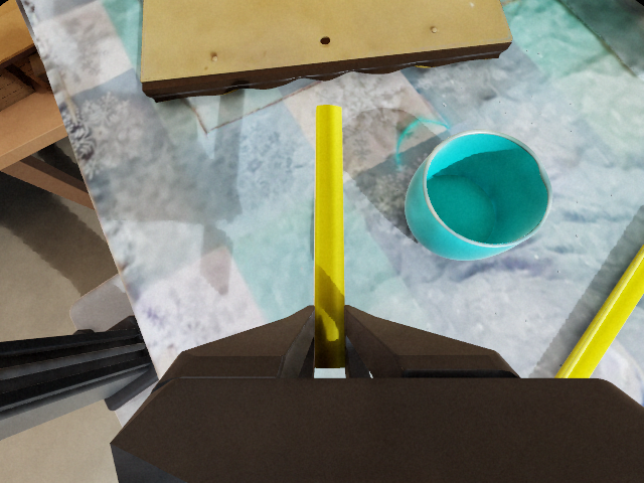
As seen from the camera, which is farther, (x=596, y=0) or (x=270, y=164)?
(x=596, y=0)

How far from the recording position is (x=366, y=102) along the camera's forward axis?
0.785 ft

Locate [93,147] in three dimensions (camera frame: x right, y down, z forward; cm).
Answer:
(-18.8, -7.7, 23.7)

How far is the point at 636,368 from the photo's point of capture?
0.188 meters

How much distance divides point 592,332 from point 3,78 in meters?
0.985

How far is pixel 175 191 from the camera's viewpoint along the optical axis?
0.741 ft

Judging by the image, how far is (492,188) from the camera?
211mm

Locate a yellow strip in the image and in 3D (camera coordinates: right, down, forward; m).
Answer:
[606, 333], at (0.182, 0.059, 0.185)

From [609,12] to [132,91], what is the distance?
0.421 metres

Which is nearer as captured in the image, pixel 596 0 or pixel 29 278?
pixel 596 0

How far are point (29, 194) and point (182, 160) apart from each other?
121.4 cm

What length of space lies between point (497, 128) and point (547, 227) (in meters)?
0.086

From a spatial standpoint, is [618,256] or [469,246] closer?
[469,246]

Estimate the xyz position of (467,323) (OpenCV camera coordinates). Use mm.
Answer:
(100, 56, 197)

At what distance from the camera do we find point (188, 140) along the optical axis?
236mm

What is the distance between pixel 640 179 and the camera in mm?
217

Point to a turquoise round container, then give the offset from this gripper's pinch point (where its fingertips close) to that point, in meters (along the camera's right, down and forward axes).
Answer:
(511,194), offset (0.127, -0.065, 0.075)

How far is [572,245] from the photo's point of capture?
208mm

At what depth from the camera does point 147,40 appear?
23.3 cm
